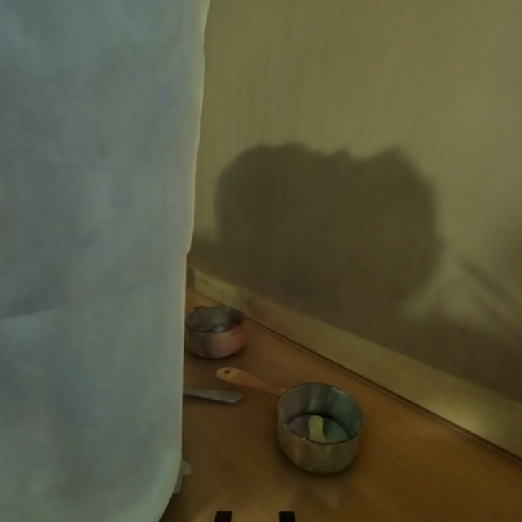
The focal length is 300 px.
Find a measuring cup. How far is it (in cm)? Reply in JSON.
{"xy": [204, 319], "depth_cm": 38.3}
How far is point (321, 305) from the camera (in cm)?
32.7
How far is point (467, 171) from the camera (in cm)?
21.4
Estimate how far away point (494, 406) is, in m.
0.223
